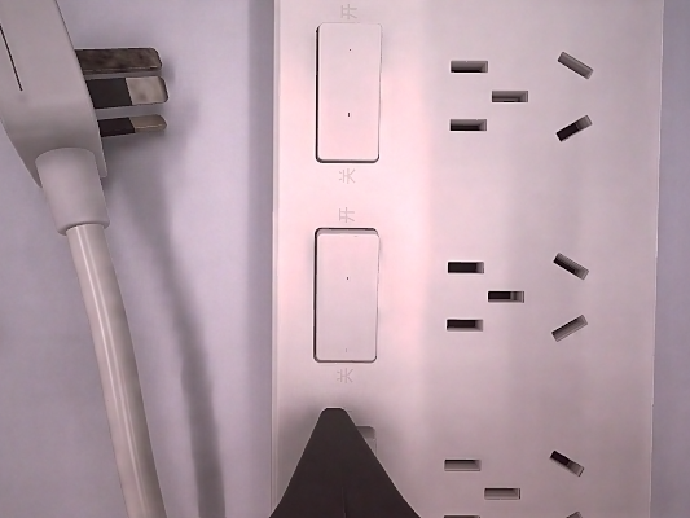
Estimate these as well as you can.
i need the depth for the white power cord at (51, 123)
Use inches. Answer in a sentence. From the look of it, the white power cord at (51, 123) is 3 inches from the camera.
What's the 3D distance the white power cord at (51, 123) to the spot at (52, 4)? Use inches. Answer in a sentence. Measured point to point, the white power cord at (51, 123) and the spot at (52, 4) are 1 inch apart.
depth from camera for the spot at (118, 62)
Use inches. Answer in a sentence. In this image, the depth of the spot at (118, 62) is roughly 4 inches.
